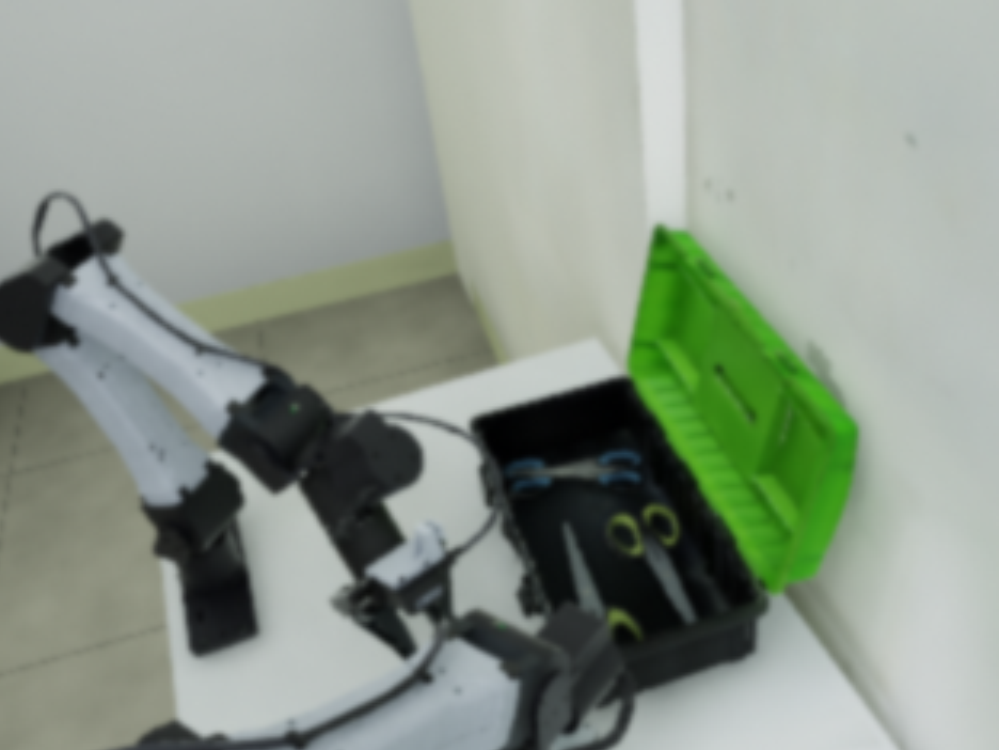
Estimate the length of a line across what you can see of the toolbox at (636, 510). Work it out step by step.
Real span ≈ 34.3 cm
Edges: (536, 615), (792, 349)
Span in pixels = √((792 - 536)² + (615 - 349)²) = 369 px
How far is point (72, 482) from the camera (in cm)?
238.9
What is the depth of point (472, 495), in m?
1.225
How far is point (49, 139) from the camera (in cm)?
242.5
